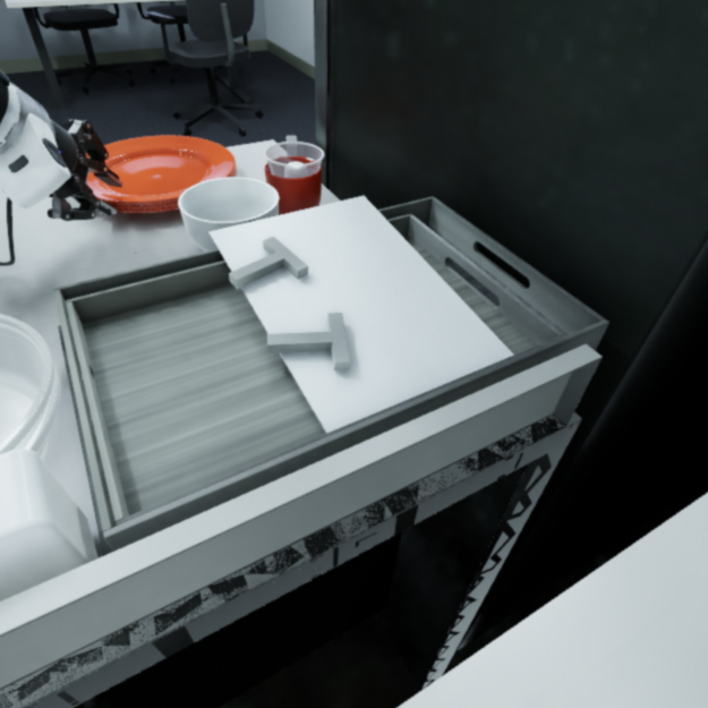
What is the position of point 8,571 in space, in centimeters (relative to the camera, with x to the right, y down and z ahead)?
(-20.0, 12.6, 29.0)

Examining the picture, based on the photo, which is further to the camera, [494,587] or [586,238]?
[494,587]

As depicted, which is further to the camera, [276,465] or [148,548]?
[276,465]

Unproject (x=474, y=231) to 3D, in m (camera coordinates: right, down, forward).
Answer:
(0.145, -0.147, 0.599)

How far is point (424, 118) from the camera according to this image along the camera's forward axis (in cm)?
65.9

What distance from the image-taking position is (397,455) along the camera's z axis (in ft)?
1.285

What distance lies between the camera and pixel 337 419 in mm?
416

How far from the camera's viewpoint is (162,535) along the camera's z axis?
29.8 centimetres

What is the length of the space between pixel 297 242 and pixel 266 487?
12.56 inches

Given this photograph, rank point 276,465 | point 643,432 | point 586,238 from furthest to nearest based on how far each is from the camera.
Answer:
point 643,432
point 586,238
point 276,465

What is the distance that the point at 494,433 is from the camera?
460 mm

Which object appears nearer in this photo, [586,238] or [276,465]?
[276,465]

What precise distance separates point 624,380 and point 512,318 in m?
0.133

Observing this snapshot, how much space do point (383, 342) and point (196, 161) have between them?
59.4cm

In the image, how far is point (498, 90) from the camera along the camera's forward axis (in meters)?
0.534

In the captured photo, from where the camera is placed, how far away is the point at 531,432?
1.587ft

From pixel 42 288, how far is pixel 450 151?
542mm

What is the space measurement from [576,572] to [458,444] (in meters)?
1.128

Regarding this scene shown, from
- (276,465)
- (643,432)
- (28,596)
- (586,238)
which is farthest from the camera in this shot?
(643,432)

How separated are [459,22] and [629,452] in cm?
62.2

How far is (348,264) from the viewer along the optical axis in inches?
21.49

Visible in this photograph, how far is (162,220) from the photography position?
0.754 metres

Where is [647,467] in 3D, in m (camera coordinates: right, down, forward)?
(0.520, 0.201, 0.882)
